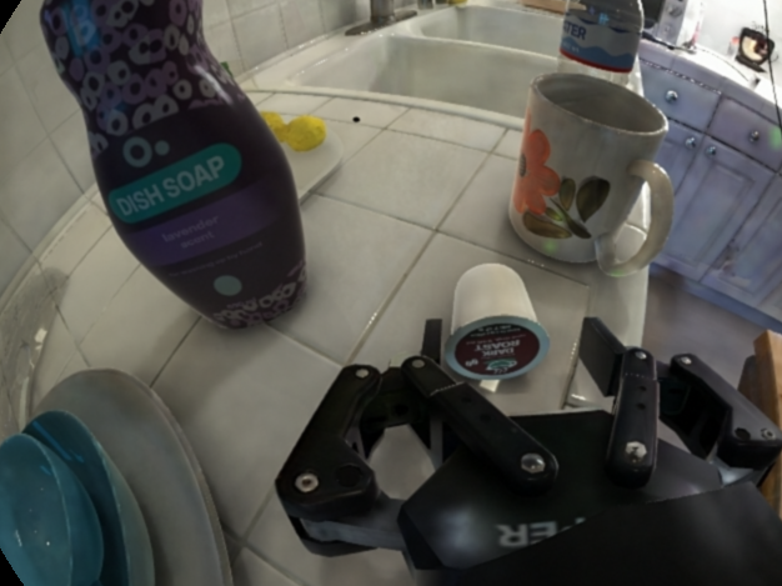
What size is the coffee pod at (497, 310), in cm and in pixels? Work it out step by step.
Real size ≈ 5.9 cm
Edge pixels: (497, 263), (497, 379)
Size in the image = 379 - 263 = 116 px
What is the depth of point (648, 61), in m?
0.74
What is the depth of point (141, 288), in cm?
21.0
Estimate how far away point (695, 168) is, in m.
0.92
